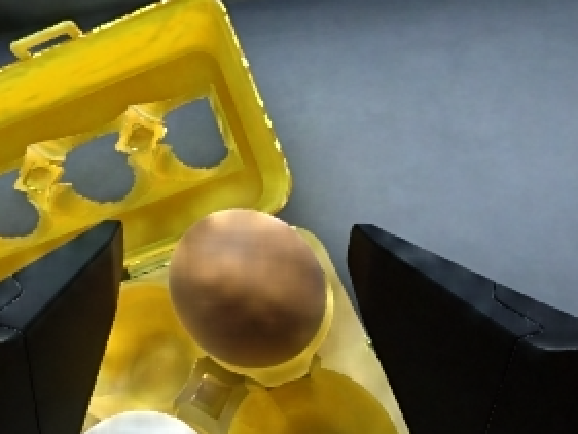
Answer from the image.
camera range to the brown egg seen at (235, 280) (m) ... 0.118
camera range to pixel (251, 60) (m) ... 0.260
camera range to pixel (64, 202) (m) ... 0.180
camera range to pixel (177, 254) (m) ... 0.126
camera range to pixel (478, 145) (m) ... 0.210
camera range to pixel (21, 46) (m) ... 0.163
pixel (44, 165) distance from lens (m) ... 0.172
